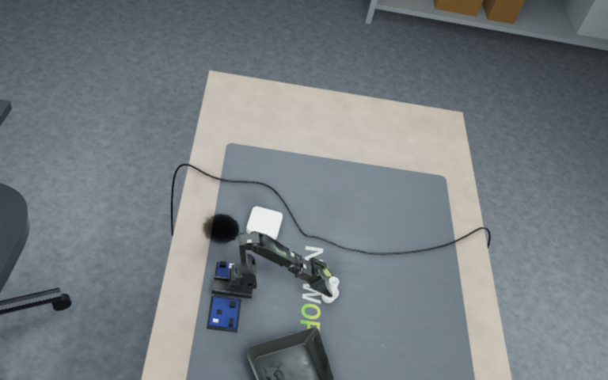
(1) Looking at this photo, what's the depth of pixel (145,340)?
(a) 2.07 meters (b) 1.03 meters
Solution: a
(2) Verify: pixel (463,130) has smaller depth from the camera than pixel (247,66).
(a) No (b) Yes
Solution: b
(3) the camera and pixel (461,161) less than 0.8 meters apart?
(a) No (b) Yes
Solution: a
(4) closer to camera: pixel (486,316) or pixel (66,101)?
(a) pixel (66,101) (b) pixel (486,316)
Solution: b
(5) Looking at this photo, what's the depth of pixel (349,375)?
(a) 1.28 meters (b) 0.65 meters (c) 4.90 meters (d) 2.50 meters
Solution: a
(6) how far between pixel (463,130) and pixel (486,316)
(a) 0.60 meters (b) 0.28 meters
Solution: a
